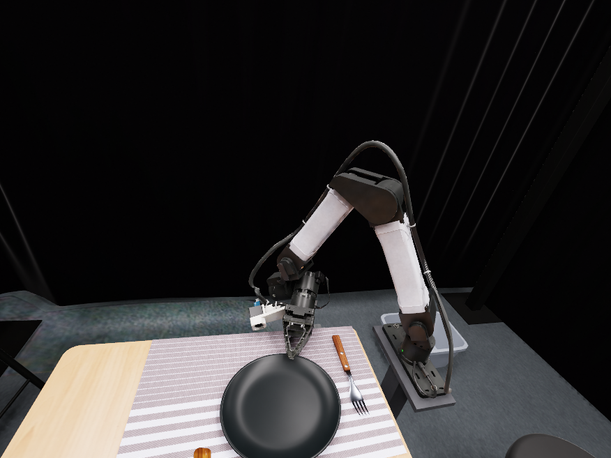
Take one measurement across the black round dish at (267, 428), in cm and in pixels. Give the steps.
Real span: about 20.9 cm
Edges: (219, 411), (341, 411)
Apparent span = 341 - 219 = 122 px
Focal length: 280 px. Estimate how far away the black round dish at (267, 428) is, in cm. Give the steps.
Distance from the camera = focal length * real span / apparent span = 280 * 20.9 / 122 = 48.0 cm
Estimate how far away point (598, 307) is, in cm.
141.3
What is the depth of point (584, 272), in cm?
146.6
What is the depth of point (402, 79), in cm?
110.2
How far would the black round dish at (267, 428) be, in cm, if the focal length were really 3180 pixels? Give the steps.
Distance from the camera = focal length * real span / apparent span = 3180 * 20.9 / 122 = 544.8 cm
